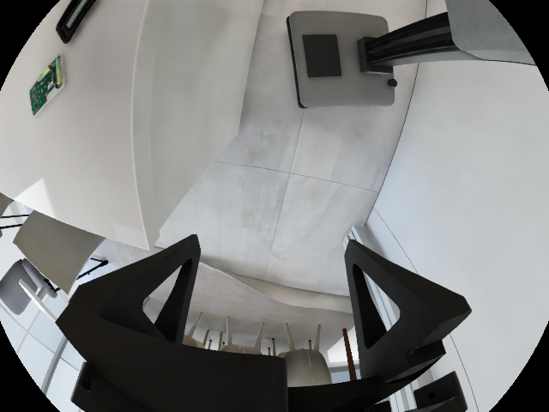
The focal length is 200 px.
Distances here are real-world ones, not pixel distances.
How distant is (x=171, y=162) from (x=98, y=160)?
0.138 meters

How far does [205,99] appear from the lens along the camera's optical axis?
0.420 meters

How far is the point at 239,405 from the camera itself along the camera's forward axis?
1.01 inches

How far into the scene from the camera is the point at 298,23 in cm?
61.5

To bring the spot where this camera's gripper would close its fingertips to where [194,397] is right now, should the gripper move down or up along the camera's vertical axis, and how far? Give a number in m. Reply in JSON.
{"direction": "down", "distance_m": 0.016}

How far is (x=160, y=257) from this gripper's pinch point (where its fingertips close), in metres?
0.063

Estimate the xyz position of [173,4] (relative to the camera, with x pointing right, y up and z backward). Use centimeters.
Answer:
(-13.5, 26.9, -15.4)

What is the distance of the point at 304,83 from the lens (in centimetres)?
76.0

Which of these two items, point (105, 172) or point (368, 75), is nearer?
point (105, 172)

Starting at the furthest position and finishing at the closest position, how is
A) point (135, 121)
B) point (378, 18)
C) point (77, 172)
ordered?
point (378, 18) → point (77, 172) → point (135, 121)

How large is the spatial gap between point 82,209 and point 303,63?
88.6 cm

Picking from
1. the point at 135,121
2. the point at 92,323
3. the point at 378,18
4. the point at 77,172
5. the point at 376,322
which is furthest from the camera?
the point at 378,18

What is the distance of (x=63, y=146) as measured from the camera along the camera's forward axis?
181 mm

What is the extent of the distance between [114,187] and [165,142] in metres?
0.112

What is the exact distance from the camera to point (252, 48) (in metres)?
0.819

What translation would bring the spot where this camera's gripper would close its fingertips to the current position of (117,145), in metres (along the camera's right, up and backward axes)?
(-0.191, 0.097, -0.073)

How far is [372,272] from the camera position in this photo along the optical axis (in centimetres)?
8.3

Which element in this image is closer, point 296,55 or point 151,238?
point 151,238

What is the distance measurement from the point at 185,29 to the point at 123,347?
376mm

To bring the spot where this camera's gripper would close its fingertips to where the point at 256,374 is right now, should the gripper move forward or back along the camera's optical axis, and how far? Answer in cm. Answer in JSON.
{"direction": "back", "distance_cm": 8.6}

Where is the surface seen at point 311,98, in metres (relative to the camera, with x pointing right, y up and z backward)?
(0.160, 0.463, -0.788)

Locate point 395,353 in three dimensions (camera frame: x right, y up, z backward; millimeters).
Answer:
(46, -56, -54)

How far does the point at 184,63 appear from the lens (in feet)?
0.853

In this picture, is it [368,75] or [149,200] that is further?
[368,75]

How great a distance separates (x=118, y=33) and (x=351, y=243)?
30.4 cm

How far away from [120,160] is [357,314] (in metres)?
0.283

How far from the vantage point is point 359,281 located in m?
0.101
